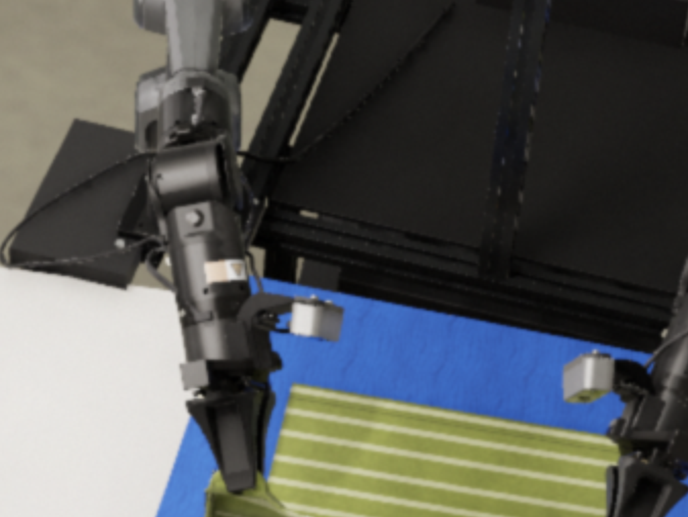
how far past pixel 233,274 is pixel 111,332, depth-wise
a. 0.28 meters b. 0.53 meters
-> b. 0.53 meters
how far past pixel 454,501 is pixel 329,225, depth-wise
a. 0.37 meters b. 0.24 meters
-> a. 0.37 meters
how far past pixel 207,278 is pixel 23,354, depth-wise
a. 0.83 meters b. 0.19 meters c. 0.31 meters d. 0.51 meters
-> d. 0.51 meters
